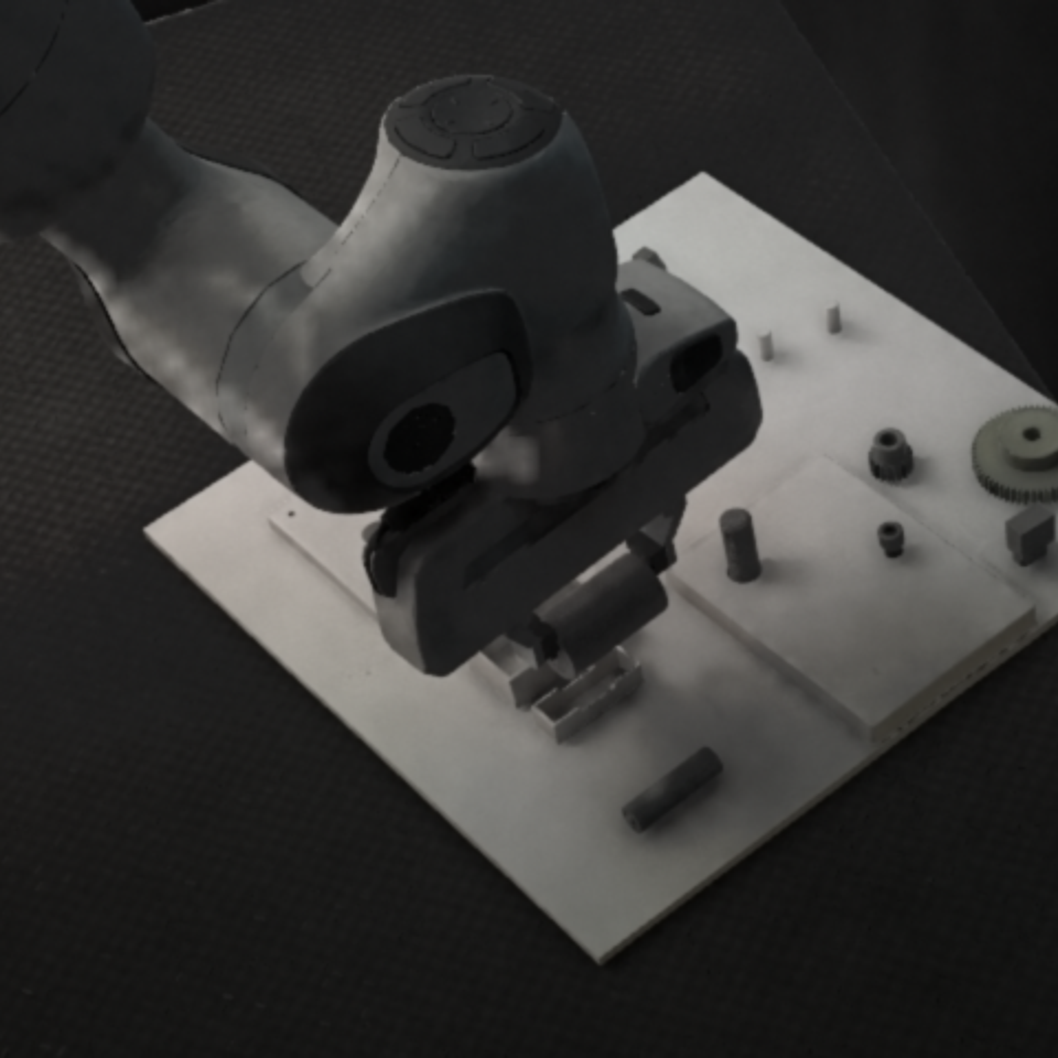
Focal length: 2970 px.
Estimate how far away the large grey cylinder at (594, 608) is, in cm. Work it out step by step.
True size ≈ 3.3 cm
Edge pixels: (578, 586), (620, 643)
Size in the image = √((620 − 578)² + (643 − 586)²) = 71 px
Depth = focal length × true size ÷ size in the image = 2970 × 3.3 ÷ 71 = 138.0 cm
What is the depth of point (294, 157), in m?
1.753
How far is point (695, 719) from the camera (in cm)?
139.7
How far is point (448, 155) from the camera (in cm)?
113.4
